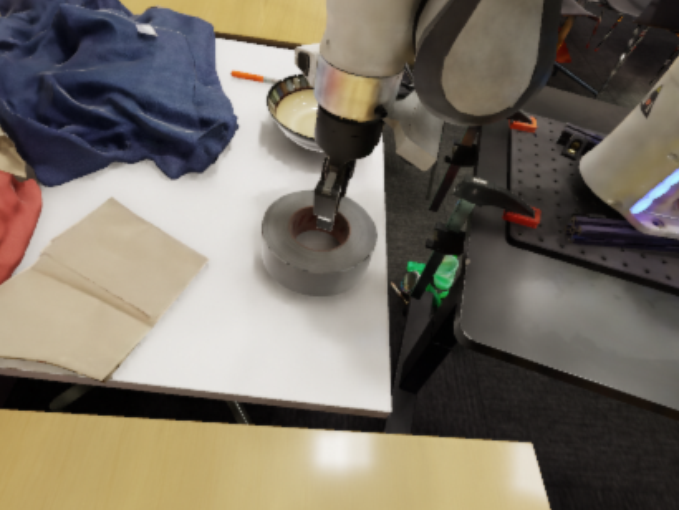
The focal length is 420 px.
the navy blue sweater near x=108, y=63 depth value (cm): 69.1
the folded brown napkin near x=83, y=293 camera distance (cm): 47.4
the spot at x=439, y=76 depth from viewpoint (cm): 31.1
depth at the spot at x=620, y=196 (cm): 53.5
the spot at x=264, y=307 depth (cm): 51.5
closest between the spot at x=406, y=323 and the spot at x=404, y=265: spot at x=406, y=323
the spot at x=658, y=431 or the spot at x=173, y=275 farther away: spot at x=658, y=431
